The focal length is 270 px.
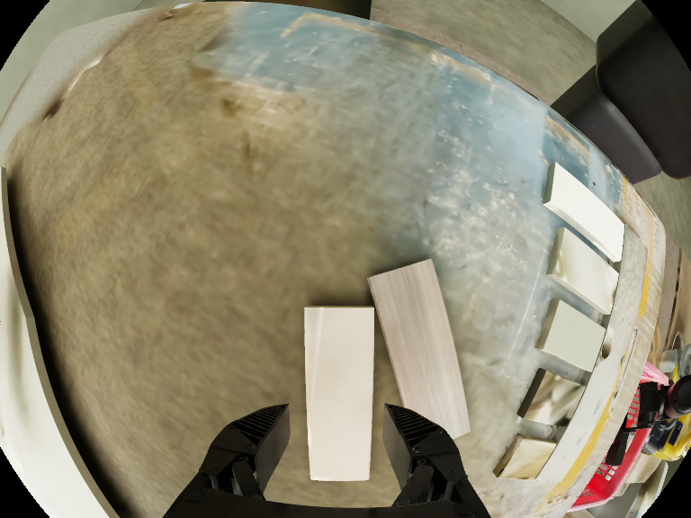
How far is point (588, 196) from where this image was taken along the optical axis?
0.19m

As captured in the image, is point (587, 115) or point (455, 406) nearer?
point (455, 406)

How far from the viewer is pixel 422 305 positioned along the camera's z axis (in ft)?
0.59

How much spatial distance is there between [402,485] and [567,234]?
236mm

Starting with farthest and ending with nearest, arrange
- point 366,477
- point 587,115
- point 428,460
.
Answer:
point 587,115
point 366,477
point 428,460

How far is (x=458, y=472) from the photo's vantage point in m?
0.07

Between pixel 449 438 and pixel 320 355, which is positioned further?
pixel 320 355

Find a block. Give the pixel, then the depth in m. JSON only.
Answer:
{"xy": [566, 256], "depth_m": 0.185}

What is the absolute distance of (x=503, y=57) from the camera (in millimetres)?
1115

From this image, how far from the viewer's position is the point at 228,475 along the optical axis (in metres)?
0.08

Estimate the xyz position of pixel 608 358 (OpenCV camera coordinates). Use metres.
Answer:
(0.279, 0.106, 0.176)

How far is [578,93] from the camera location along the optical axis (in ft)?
0.85

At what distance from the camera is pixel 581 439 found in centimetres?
16.7

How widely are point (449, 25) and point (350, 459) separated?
76.82 inches

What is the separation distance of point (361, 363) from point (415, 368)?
3.9 centimetres

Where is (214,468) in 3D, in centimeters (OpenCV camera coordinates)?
(-5.0, 8.1, 7.4)

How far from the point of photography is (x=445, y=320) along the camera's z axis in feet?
0.59

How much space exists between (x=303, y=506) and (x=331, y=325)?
130mm
